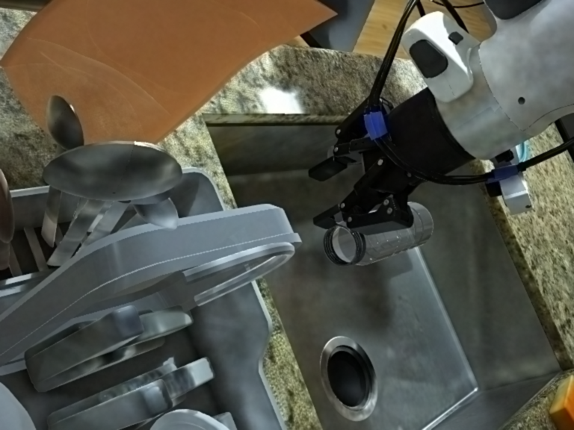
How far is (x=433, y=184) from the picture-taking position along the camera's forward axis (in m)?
1.035

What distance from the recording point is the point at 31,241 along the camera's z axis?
0.381 metres

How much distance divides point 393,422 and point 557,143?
0.671 m

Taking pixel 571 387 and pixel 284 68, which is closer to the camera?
pixel 284 68

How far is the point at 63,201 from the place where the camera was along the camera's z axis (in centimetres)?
37.1

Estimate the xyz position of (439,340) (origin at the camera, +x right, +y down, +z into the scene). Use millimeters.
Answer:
(228, 187, 1010)

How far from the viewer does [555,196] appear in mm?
1139

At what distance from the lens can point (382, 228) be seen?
61.2 centimetres

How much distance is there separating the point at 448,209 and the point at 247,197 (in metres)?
0.350

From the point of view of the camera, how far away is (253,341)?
43.4cm

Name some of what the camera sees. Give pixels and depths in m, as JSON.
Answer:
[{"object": "spoon", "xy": [64, 128], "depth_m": 0.248}, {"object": "utensils", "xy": [97, 171], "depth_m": 0.200}]

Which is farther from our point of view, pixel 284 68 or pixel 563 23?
pixel 284 68

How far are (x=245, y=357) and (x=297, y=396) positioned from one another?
0.121m

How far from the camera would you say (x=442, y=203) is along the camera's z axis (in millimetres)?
1029

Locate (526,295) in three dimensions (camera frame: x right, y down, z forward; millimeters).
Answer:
(341, 115, 961)

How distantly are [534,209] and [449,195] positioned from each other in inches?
5.62

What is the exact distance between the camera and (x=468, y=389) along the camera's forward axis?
101.4cm

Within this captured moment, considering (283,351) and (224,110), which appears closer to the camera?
(283,351)
